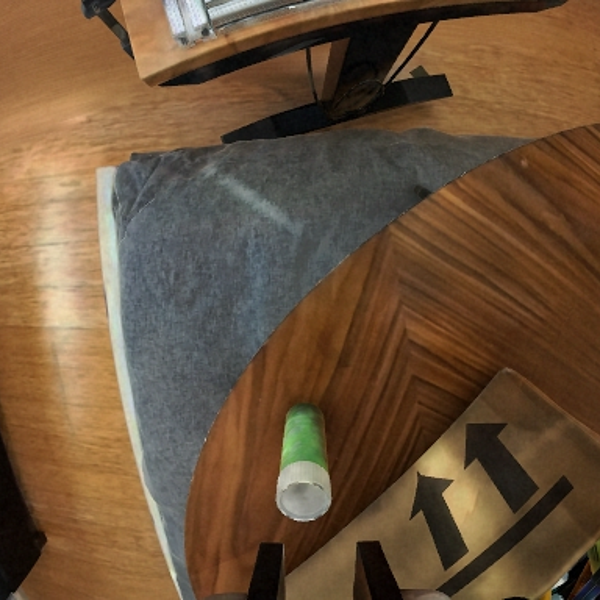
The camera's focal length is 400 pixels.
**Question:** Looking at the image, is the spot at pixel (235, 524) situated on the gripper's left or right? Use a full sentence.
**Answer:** Relative to my fingers, the spot at pixel (235, 524) is on my left.

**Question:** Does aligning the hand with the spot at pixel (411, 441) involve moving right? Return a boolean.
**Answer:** true

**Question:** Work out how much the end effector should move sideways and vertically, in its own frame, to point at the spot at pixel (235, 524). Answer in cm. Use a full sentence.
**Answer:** Aligning the claw with the spot at pixel (235, 524) in the end effector's frame takes 4.3 cm left and 3.3 cm down.

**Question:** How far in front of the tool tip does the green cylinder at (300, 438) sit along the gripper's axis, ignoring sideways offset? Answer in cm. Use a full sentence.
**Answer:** The green cylinder at (300, 438) lies ahead of the gripper tips, along the gripper axis, by 4.1 cm.

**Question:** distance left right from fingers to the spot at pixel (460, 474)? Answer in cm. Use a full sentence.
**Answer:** The off-center distance of the spot at pixel (460, 474) from the gripper centerline is 6.1 cm right.

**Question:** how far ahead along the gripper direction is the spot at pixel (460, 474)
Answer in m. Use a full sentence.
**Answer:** Projected onto the approach axis, the distance from the fingertips to the spot at pixel (460, 474) comes to 0.045 m.

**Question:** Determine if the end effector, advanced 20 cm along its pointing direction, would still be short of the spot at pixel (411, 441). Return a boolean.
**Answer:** false

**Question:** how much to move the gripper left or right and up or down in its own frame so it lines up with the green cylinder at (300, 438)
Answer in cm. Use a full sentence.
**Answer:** To center the green cylinder at (300, 438) on the tool axis, the gripper moves 0.6 cm left and 3.3 cm up.

